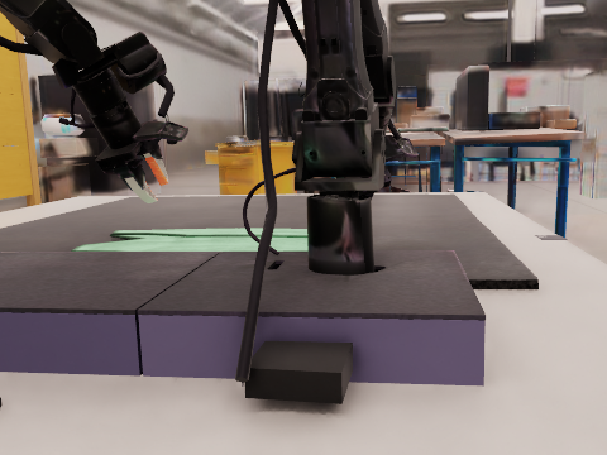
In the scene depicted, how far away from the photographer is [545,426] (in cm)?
34.4

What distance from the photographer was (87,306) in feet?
1.476

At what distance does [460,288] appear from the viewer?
463 mm

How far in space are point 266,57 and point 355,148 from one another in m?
0.116

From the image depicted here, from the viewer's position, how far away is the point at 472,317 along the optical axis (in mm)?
395

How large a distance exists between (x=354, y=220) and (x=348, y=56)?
0.487 ft

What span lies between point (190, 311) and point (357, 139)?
0.220 metres

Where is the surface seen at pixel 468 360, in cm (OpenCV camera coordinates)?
(12.1, 9.8, 40.1)

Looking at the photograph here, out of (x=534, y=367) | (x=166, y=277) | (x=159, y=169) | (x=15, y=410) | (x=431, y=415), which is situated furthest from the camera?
(x=159, y=169)

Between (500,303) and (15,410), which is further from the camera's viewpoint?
(500,303)

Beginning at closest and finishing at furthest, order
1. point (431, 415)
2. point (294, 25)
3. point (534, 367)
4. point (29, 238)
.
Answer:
point (431, 415), point (534, 367), point (294, 25), point (29, 238)

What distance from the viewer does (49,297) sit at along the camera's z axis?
480 mm

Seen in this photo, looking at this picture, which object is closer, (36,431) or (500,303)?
(36,431)

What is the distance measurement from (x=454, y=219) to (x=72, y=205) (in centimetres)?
113.7

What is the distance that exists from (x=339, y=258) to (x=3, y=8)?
0.537 metres

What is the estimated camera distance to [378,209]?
1.306 metres

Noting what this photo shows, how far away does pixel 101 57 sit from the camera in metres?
0.761

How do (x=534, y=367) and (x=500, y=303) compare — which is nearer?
(x=534, y=367)

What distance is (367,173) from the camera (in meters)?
0.542

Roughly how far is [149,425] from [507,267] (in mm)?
501

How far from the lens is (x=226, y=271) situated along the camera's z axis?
554 millimetres

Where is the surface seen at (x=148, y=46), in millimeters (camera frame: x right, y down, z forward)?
(-224, -263, 818)

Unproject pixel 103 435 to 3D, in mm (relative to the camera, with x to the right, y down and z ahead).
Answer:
(-126, 132, 358)
